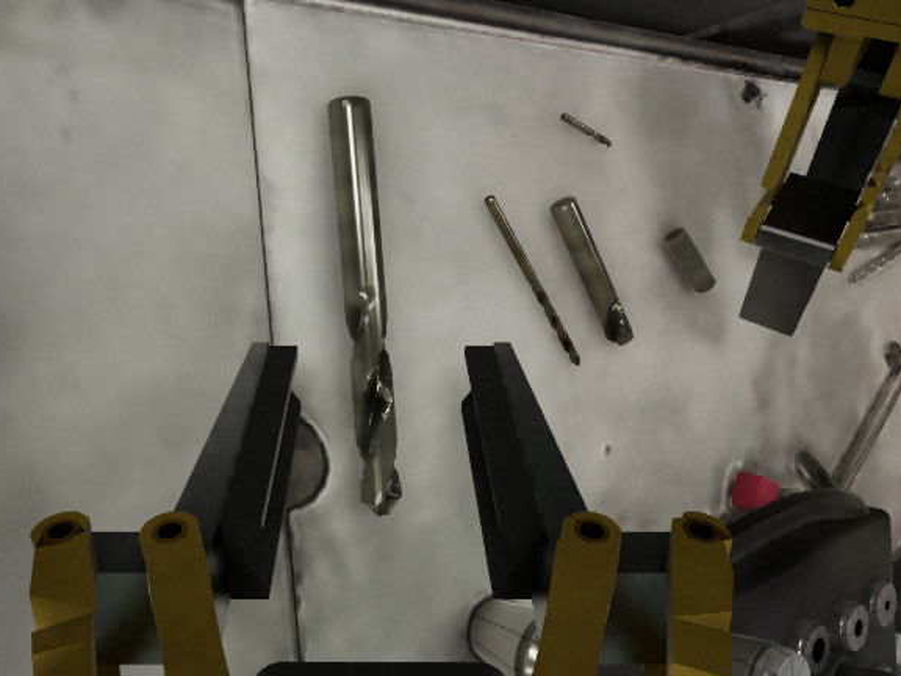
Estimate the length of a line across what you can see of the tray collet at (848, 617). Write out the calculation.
Real size ≈ 2.5 cm
Edge pixels: (848, 600), (848, 650)
Apparent size = 650 - 600 = 50 px
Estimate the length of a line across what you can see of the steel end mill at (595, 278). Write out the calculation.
Real size ≈ 7.1 cm
Edge pixels: (560, 198), (625, 345)
Apparent size = √((625 - 560)² + (345 - 198)²) = 161 px
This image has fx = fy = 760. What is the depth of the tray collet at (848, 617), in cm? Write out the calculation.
Depth = focal length · real size / apparent size = 760 · 2.5 / 50 = 38.0 cm
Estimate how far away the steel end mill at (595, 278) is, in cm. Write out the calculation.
Depth = focal length · real size / apparent size = 760 · 7.1 / 161 = 33.5 cm
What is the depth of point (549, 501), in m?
0.141
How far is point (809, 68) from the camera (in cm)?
21.2
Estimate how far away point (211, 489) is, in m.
0.144
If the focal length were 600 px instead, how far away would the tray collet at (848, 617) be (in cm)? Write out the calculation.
Depth = focal length · real size / apparent size = 600 · 2.5 / 50 = 30.0 cm
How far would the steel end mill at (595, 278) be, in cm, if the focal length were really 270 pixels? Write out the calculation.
Depth = focal length · real size / apparent size = 270 · 7.1 / 161 = 11.9 cm
